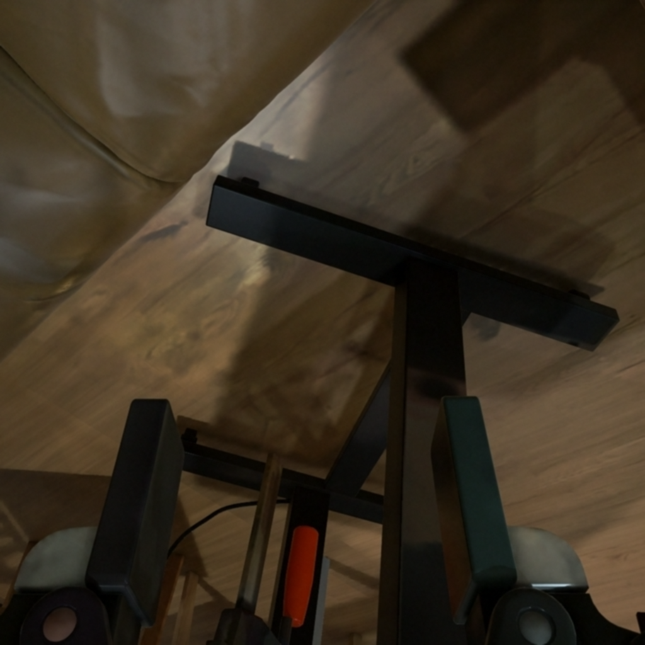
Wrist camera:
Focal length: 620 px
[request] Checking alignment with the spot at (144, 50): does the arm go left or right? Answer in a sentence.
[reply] I'd say left.
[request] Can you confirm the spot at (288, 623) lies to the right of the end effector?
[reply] No.
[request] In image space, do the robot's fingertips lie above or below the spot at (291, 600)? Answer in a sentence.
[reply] The robot's fingertips appear above the spot at (291, 600) in the camera image.
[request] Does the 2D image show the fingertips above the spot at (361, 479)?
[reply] Yes.
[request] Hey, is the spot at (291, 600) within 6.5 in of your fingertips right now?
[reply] No.
